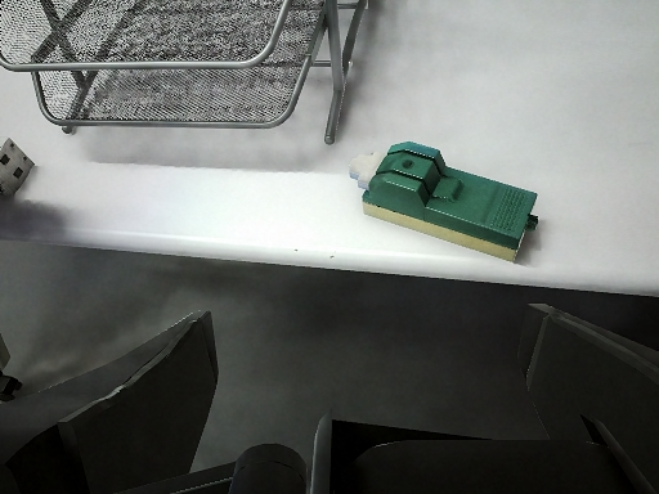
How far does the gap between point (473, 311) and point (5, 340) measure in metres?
1.21

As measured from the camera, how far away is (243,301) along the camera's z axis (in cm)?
122.5

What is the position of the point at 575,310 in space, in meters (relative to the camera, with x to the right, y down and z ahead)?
(0.558, 0.144, 1.079)

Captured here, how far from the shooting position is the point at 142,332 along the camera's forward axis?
1.22m

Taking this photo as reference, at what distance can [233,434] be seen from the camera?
41.13 inches

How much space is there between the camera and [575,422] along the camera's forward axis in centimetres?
9.9

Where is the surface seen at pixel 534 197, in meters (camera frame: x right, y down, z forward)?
(0.141, -0.034, 0.328)

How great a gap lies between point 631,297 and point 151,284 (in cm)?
118.8

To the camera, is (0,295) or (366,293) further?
(0,295)

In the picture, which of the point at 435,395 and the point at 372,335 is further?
the point at 372,335

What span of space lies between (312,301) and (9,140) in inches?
32.48

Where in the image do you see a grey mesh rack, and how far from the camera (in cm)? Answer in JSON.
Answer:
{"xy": [331, 21], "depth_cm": 40.0}

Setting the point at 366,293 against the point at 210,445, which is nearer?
the point at 210,445

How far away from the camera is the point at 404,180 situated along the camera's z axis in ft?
1.08

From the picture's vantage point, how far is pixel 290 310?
1190mm

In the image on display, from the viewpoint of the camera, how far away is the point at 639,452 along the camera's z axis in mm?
79

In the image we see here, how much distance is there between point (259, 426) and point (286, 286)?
0.35 m

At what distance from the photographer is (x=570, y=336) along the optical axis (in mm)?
100
